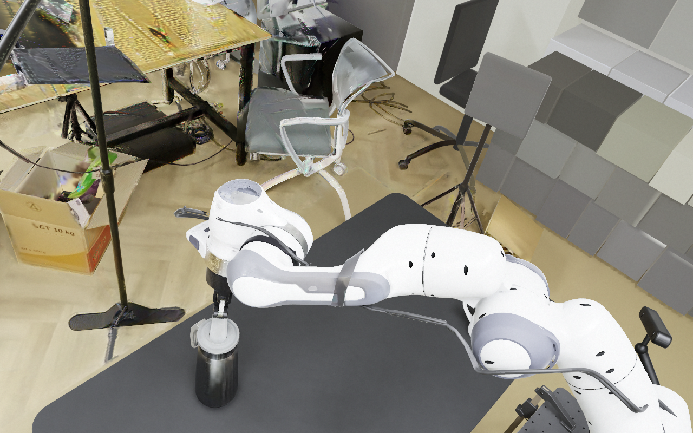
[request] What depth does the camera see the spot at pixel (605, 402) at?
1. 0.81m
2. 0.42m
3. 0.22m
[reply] 1
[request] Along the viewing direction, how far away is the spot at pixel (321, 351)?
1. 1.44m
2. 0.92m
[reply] 1
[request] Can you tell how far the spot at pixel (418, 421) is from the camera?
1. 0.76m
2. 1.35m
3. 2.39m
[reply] 2
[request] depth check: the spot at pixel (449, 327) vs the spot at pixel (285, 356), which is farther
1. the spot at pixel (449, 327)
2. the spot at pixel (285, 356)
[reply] 2
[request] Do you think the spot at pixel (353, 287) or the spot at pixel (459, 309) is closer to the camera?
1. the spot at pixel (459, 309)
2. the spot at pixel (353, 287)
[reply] 2
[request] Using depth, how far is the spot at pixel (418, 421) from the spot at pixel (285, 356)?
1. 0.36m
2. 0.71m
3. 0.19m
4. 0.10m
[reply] 1
